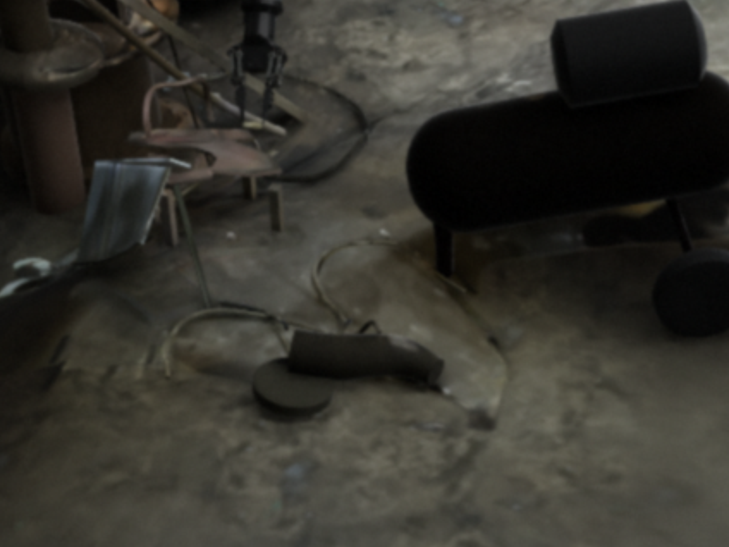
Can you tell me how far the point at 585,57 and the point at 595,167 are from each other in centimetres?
16.2

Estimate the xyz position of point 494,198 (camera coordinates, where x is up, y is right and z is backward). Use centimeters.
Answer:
(10.4, 18.1, -227.7)

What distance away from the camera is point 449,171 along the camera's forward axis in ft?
7.44

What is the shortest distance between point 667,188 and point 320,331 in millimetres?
531

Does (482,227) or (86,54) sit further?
(86,54)

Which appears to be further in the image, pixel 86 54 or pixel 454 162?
pixel 86 54

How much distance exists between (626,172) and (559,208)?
10.9 cm

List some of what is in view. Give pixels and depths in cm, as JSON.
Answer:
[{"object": "rectangular metal panel", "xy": [116, 210], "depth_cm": 250.4}, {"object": "metal pole", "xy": [24, 26], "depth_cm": 254.6}, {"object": "pink metal bracket", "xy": [232, 157], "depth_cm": 255.2}, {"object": "small black air compressor", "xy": [654, 104], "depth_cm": 226.2}]

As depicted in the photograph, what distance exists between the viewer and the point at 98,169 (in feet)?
8.49

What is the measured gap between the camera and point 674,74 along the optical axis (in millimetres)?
2205

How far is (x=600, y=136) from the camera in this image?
2.26 m

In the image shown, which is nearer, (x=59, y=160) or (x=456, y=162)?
(x=456, y=162)

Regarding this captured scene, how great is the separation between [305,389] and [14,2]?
31.01 inches

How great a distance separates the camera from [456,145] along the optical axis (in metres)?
2.27

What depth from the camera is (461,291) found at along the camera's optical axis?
236.5 cm

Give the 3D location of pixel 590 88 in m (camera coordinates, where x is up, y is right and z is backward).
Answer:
(0.251, 0.307, -2.210)

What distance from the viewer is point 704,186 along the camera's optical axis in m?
2.30

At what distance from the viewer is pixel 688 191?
2313 millimetres
